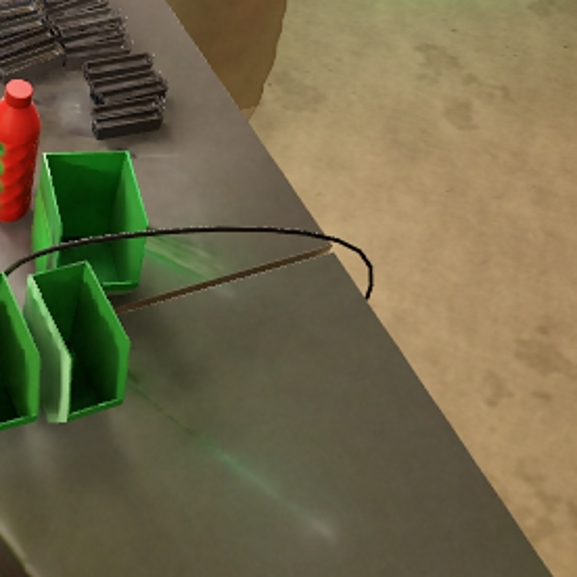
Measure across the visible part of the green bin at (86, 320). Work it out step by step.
Actual span: about 21.0 cm
Opposite edges: (64, 265), (92, 413)
Apparent span = sqrt((92 - 64)^2 + (413 - 265)^2) = 151 px
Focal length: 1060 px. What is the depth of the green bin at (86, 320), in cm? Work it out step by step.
Distance from the camera = focal length * actual span / apparent span = 1060 * 21.0 / 151 = 147.4 cm
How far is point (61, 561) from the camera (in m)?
1.447
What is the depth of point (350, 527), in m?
1.571
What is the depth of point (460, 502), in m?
1.637
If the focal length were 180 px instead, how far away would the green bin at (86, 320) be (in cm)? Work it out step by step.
Distance from the camera = focal length * actual span / apparent span = 180 * 21.0 / 151 = 25.0 cm
